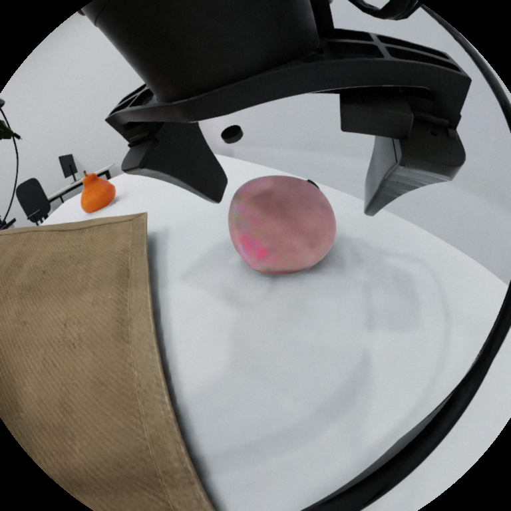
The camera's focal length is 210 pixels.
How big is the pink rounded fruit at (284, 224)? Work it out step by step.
True span ≈ 6.4 cm
Endpoints: (228, 224), (336, 224)
Span in the image = 336 - 228 = 108 px
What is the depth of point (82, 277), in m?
0.11
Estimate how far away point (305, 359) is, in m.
0.08
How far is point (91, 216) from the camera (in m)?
0.31
